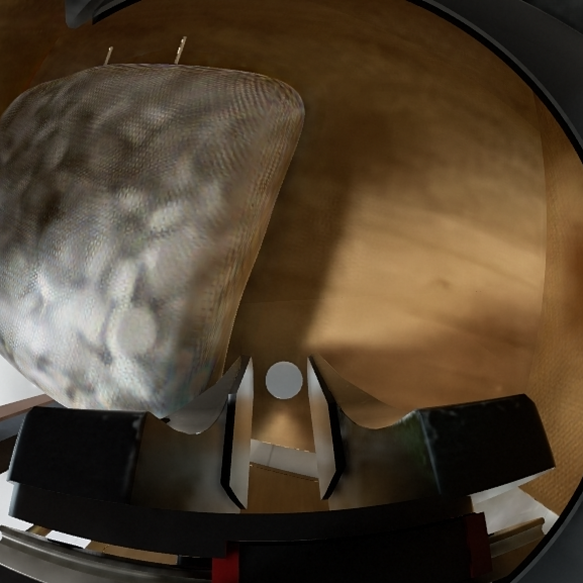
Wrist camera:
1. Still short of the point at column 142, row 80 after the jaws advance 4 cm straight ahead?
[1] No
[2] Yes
[2]
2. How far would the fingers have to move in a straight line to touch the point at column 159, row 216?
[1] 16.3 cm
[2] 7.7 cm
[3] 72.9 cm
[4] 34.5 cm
[2]
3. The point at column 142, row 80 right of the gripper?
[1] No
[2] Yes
[1]
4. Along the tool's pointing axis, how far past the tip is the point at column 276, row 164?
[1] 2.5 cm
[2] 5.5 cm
[2]
